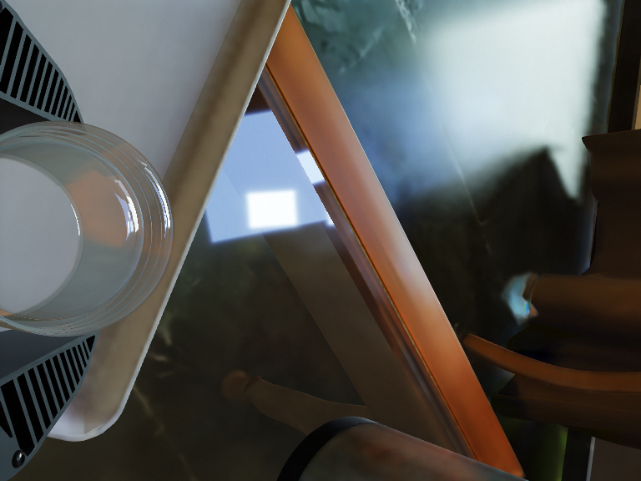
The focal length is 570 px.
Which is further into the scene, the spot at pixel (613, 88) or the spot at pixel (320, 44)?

the spot at pixel (613, 88)

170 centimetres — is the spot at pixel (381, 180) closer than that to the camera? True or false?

true

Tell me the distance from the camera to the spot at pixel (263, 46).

about 30.2 centimetres

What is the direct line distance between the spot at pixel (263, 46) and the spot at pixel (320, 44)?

about 55.2 centimetres

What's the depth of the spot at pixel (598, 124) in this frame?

about 131.1 centimetres

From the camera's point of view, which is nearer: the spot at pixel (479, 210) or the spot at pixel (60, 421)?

the spot at pixel (60, 421)

